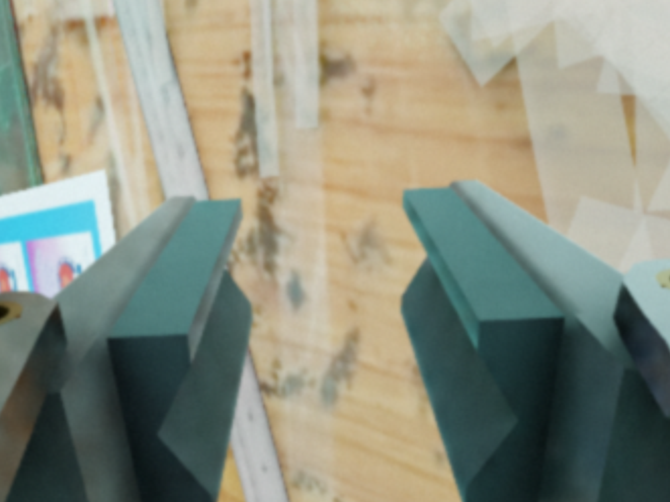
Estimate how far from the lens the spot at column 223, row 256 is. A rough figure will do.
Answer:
0.08 m
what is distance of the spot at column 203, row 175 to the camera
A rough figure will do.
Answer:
0.30 m
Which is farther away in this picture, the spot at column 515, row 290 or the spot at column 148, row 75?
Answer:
the spot at column 148, row 75
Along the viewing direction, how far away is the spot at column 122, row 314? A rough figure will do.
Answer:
0.06 m
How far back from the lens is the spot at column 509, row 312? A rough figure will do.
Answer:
0.06 m
